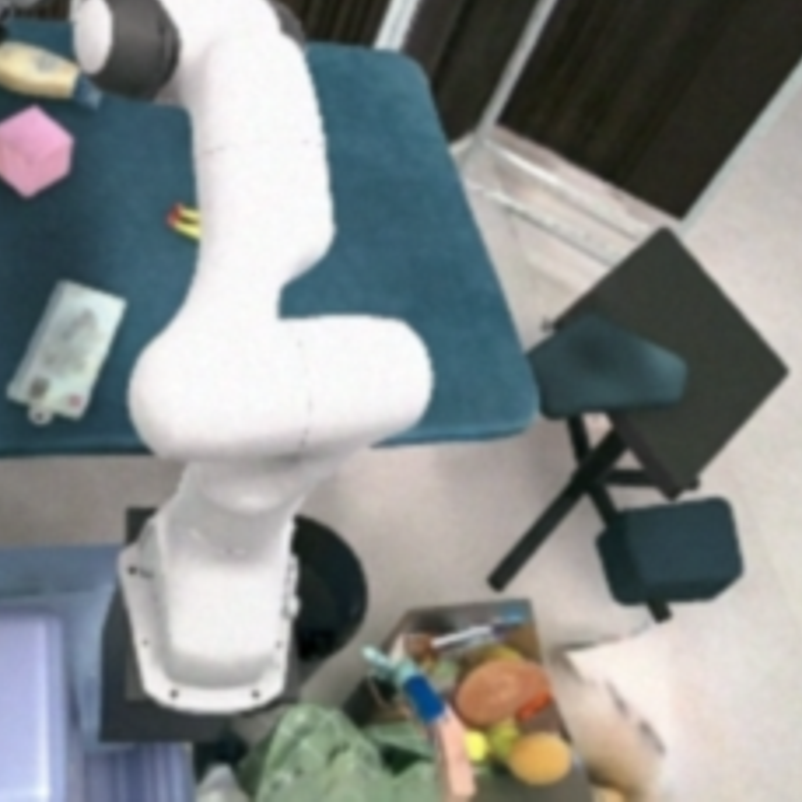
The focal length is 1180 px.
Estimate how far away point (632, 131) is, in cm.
257.0
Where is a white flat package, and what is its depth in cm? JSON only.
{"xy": [57, 362], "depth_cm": 132.6}
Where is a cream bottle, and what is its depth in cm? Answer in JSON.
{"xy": [1, 61], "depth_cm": 155.8}
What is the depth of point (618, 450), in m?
2.149
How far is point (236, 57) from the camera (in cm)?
95.0
